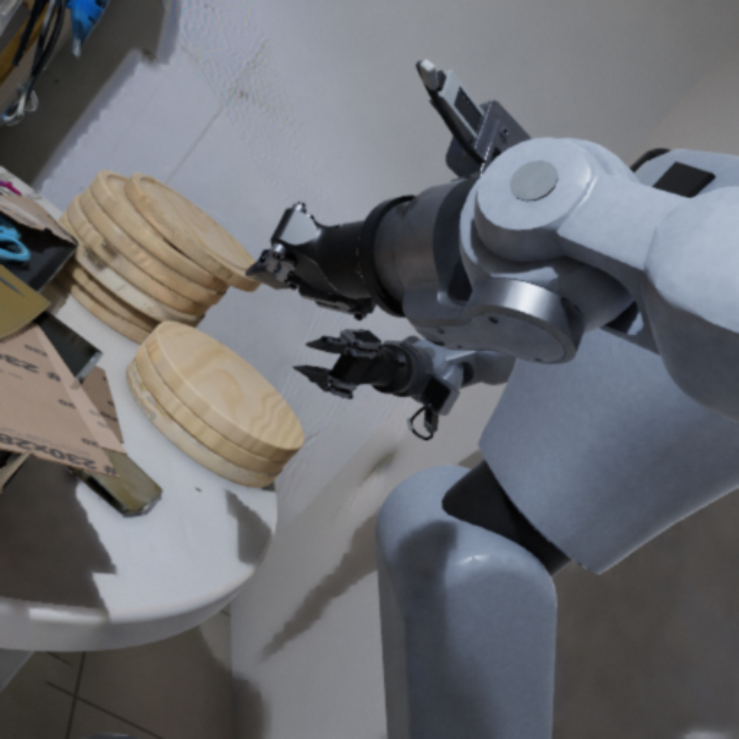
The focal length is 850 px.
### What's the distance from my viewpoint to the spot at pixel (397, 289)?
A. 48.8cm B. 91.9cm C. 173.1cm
A. 48.8cm

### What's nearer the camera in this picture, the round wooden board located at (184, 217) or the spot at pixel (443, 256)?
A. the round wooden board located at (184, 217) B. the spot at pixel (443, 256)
B. the spot at pixel (443, 256)

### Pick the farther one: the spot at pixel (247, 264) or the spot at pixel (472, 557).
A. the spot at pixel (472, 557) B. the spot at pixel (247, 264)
B. the spot at pixel (247, 264)

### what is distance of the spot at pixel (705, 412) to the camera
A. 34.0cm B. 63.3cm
B. 63.3cm

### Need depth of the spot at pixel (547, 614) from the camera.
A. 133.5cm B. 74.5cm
B. 74.5cm

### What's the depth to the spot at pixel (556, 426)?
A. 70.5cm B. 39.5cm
A. 70.5cm

